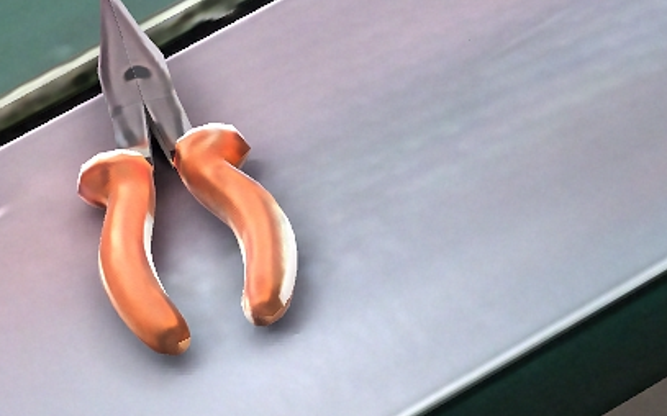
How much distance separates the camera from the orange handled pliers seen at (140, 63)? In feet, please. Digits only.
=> 4.8
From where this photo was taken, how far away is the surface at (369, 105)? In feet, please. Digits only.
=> 4.8
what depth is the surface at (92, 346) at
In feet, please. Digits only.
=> 4.6
